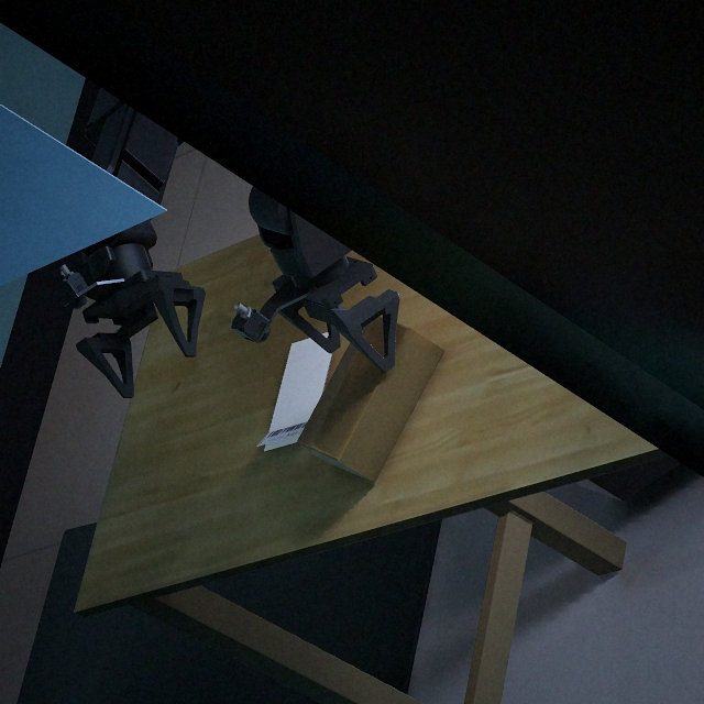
Depth ordering question: the small brown cardboard carton @ column 354, row 410 in front of the point at column 208, row 72 relative to the camera? True or false?
=> False
Given 1m, is the point at column 437, row 97 nearer the camera than that? True or false?
=> False
Depth of the point at column 531, row 515 from the viewer (m)? A rough figure will do. Digits only.
=> 3.3
In this picture, how far from the camera is the point at column 624, row 253 (m)? A rough figure will do. Digits only.
=> 1.7
